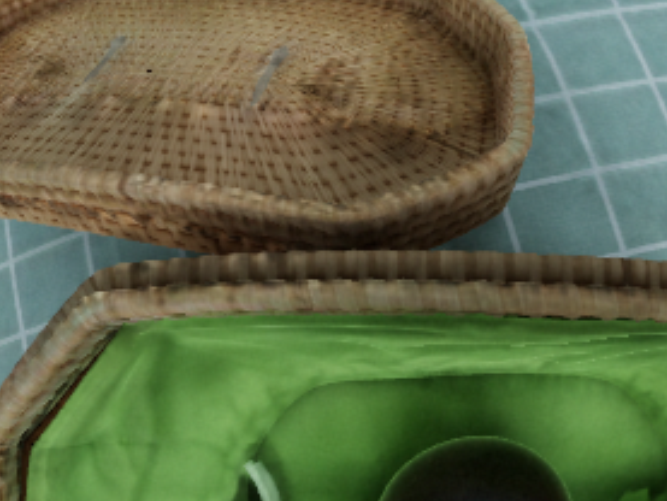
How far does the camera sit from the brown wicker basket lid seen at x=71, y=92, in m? 0.224 m.
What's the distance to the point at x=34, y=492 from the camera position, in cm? 13.3 cm.
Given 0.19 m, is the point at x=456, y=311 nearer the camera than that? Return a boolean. True
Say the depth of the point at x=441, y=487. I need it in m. 0.149 m.
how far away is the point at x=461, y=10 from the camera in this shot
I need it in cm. 23.2 cm.
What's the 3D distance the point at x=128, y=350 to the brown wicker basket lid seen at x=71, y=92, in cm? 13.7 cm.
